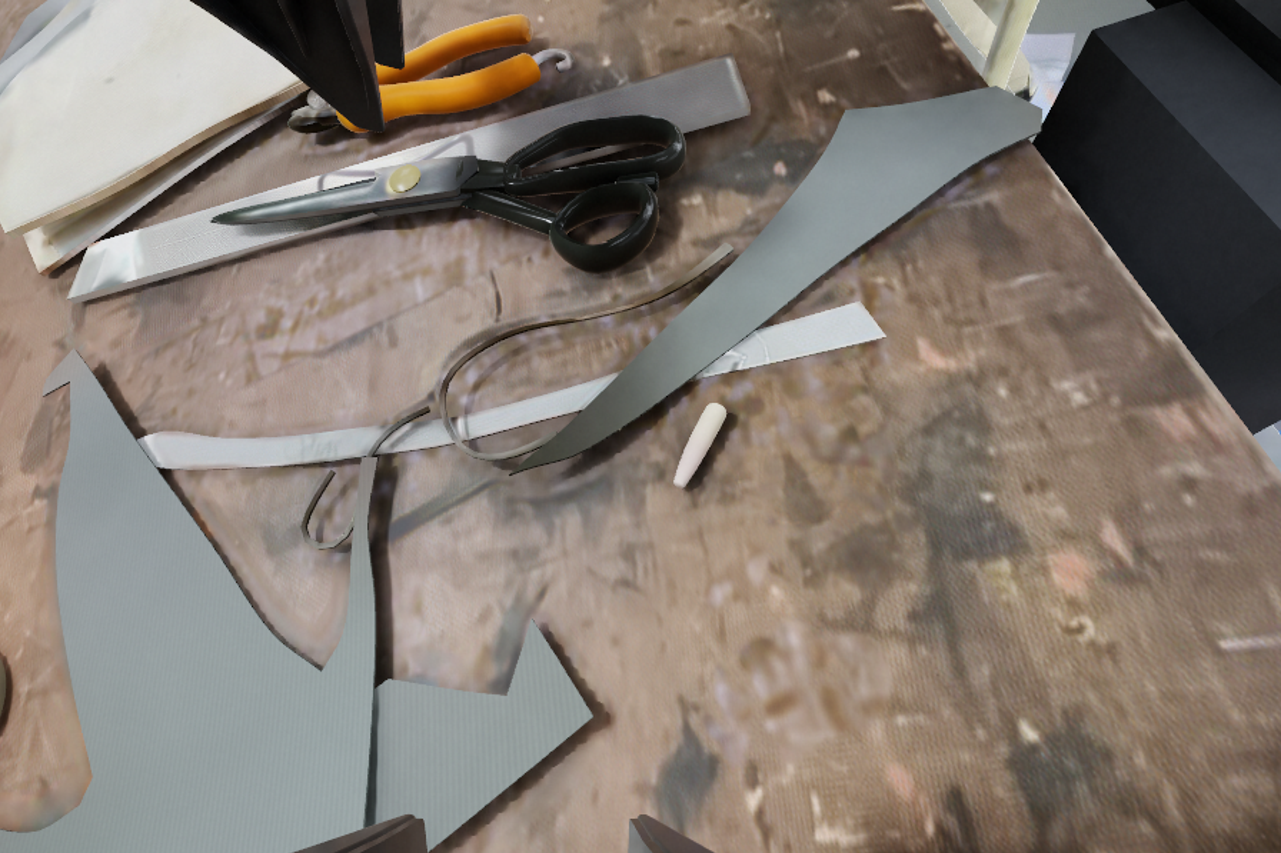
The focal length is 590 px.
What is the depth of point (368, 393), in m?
0.275
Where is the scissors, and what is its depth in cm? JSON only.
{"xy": [439, 183], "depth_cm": 29.2}
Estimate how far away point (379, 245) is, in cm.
31.4
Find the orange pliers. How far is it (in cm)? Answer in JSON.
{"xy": [488, 82], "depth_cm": 32.1}
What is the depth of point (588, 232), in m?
0.284
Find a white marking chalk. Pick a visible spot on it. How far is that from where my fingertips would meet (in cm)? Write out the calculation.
Where the fingertips would meet: at (527, 844), depth ≈ 8.0 cm
White marking chalk: at (688, 465), depth ≈ 21.6 cm
Forward = object depth − fingertip depth = 21.6 − 8.0 = 13.6 cm
Right of the fingertips ≈ 4.7 cm
Down from the fingertips ≈ -5.0 cm
Straight-line distance = √(forward² + right² + down²) = √(13.6² + 4.7² + (-5.0)²) = 15.2 cm
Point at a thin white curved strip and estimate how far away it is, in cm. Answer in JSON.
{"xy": [206, 449], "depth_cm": 28.1}
